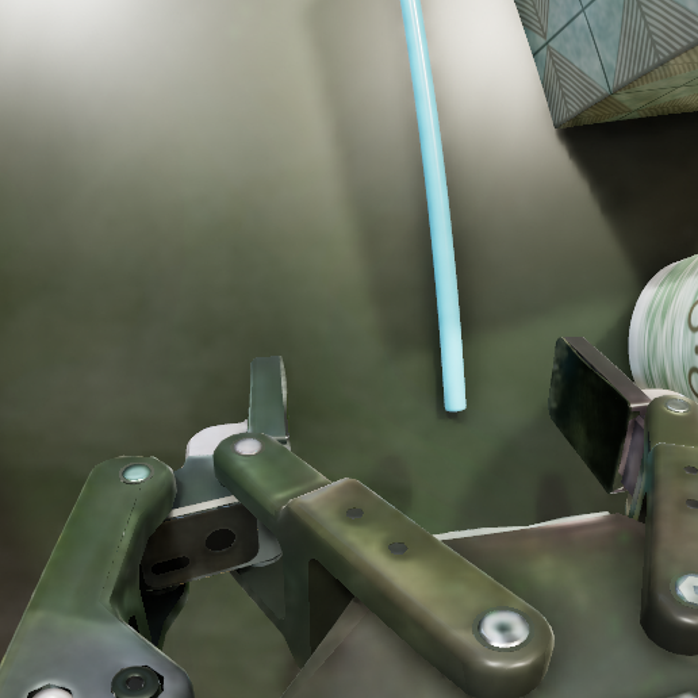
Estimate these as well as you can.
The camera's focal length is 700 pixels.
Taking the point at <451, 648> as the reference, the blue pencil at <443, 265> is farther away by 15.1cm.
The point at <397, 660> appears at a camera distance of 7.6cm.
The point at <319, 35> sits 21.9cm from the camera.
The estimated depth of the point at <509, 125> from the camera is 23.0cm.
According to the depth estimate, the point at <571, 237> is 23.4cm from the camera.
